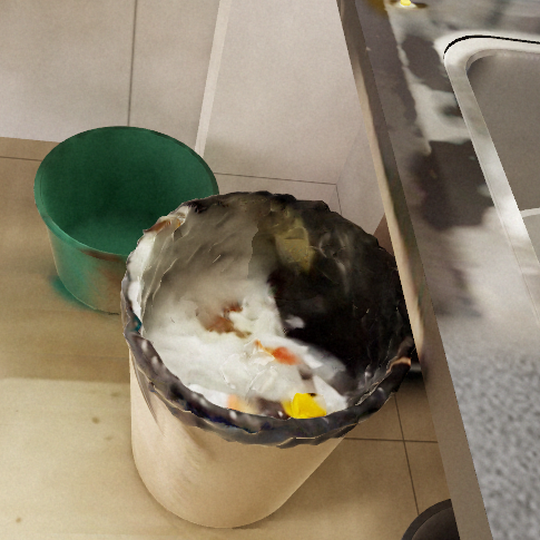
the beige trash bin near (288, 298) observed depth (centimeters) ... 120.0
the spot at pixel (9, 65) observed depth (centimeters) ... 160.9
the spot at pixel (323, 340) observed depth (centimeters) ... 115.9
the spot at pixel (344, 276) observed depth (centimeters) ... 114.5
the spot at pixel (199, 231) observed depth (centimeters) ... 109.2
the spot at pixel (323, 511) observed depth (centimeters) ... 133.3
